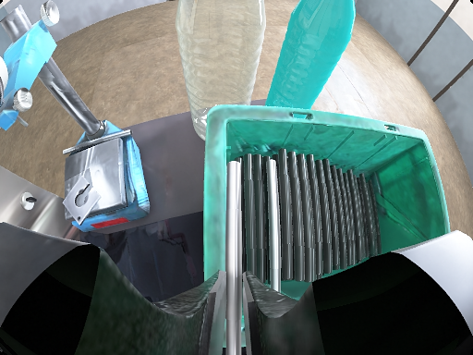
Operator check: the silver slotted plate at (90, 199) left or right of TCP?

Left!

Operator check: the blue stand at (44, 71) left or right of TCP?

Left!

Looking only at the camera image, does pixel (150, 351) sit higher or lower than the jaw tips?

Pixel (150, 351) is lower in the camera image.

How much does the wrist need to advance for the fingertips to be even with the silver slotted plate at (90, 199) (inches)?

About 4.5 in along the axis.

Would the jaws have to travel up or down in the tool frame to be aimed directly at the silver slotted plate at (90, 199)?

Go down.

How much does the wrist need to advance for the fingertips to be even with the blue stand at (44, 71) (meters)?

Estimated 0.099 m.

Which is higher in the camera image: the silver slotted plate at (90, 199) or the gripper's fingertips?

The silver slotted plate at (90, 199) is higher in the camera image.

